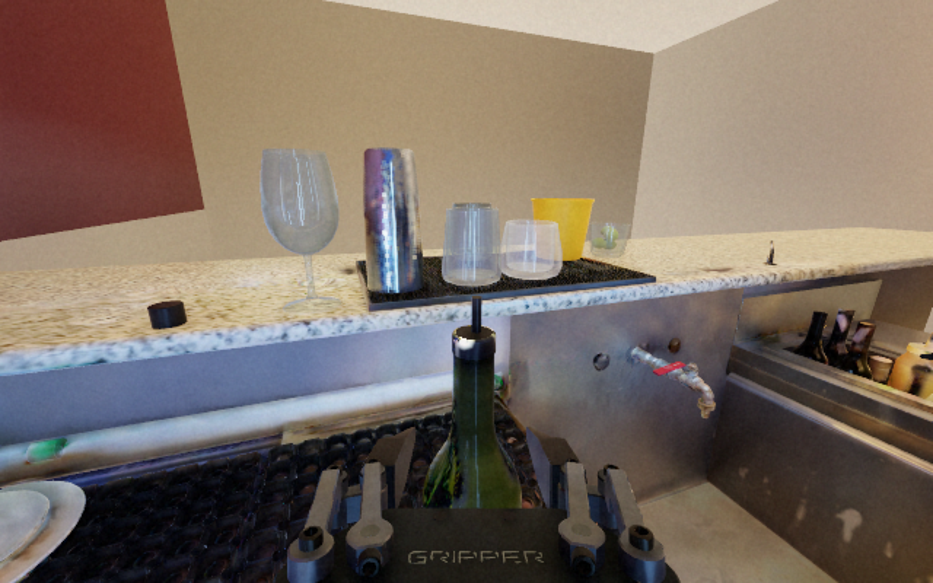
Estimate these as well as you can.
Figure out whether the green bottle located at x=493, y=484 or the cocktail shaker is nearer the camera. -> green bottle
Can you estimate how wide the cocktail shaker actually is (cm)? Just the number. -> 7.2
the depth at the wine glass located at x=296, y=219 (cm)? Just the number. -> 39.5
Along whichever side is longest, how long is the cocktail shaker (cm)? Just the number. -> 18.0
